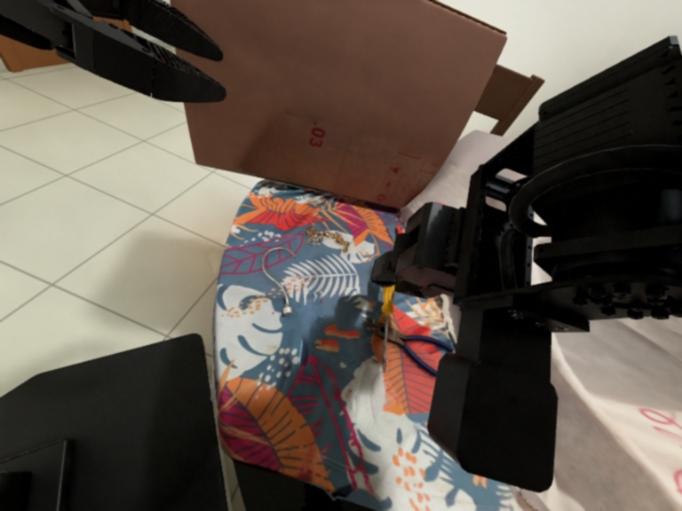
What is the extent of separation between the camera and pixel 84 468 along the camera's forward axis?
1.698 ft

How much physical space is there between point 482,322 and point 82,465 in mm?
812

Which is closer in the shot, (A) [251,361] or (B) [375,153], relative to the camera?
(A) [251,361]

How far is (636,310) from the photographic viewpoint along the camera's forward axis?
0.090 metres

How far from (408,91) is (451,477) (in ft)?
1.529

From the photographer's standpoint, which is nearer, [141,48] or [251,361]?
[141,48]

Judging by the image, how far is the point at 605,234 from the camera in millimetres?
84

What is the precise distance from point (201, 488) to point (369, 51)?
2.798 ft

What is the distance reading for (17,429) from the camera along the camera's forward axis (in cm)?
52.5

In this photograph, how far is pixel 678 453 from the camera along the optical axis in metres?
0.241

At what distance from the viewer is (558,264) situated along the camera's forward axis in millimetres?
95

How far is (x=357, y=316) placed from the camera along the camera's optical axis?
0.355 metres

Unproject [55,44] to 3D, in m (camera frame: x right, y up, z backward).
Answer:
(-0.205, 0.151, -0.184)

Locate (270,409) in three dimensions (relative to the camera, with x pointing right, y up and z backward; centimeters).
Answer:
(-7.1, -15.5, -25.9)

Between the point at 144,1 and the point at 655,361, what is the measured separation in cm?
59.6

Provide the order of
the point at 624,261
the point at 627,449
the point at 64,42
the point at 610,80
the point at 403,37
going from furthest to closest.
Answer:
the point at 403,37
the point at 627,449
the point at 64,42
the point at 610,80
the point at 624,261

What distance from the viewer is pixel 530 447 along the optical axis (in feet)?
0.373
